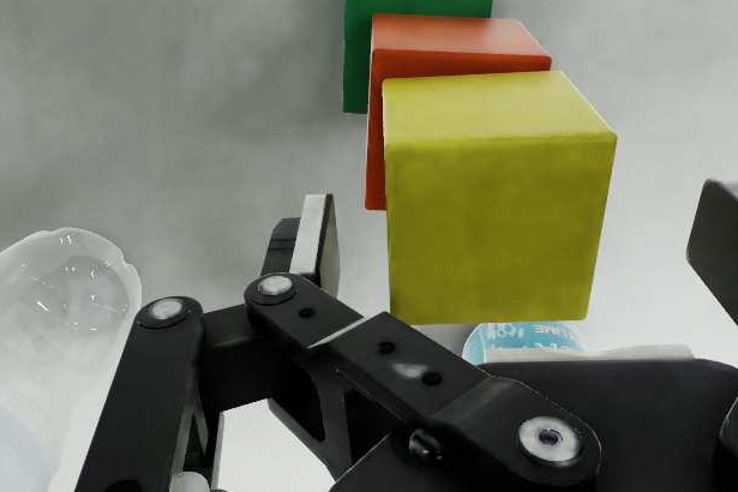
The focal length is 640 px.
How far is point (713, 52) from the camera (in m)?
0.269
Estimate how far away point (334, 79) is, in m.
0.279
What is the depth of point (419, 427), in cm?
8.0
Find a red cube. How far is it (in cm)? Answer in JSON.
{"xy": [444, 52], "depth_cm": 17.6}
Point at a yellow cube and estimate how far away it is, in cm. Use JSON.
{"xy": [492, 144], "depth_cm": 13.7}
